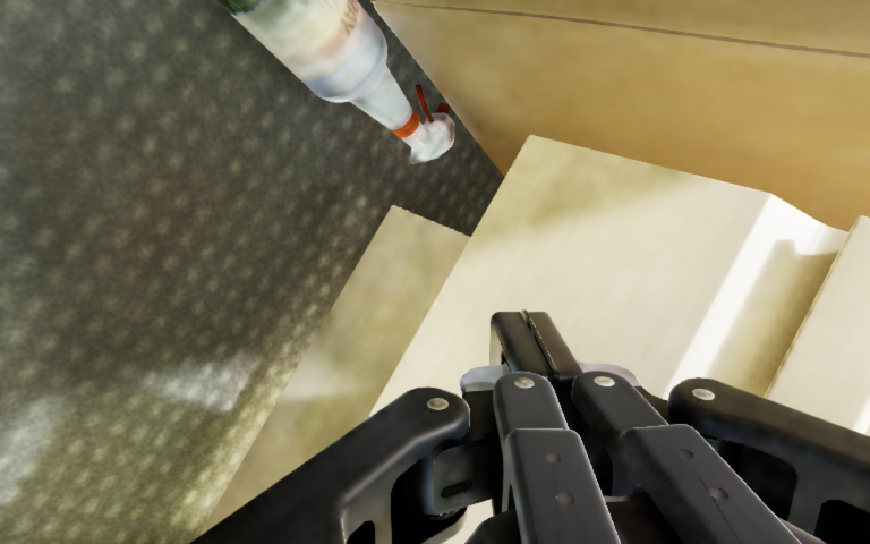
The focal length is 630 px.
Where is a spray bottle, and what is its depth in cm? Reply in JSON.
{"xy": [313, 30], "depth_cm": 51.3}
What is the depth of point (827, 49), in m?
0.29
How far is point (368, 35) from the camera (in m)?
0.55
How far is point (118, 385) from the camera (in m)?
0.59
